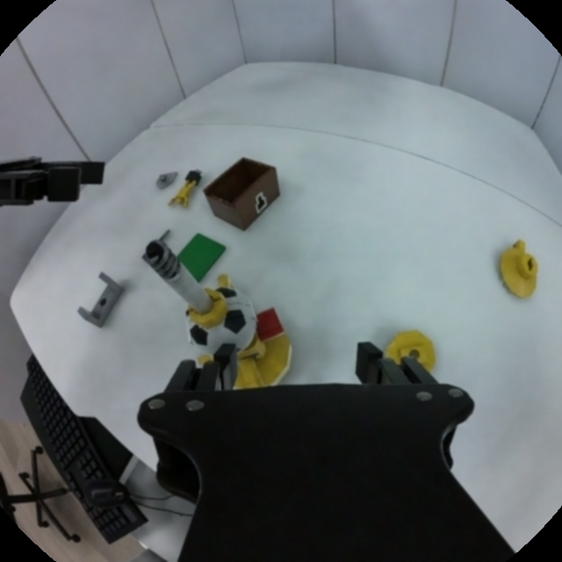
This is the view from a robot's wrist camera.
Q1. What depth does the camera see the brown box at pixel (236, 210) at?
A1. Approximately 11 inches.

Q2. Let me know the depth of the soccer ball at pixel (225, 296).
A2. Somewhere near 5 inches.

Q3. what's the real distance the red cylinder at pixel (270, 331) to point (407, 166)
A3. It's about 14 inches.

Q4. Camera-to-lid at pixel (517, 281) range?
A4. Looks like 8 inches.

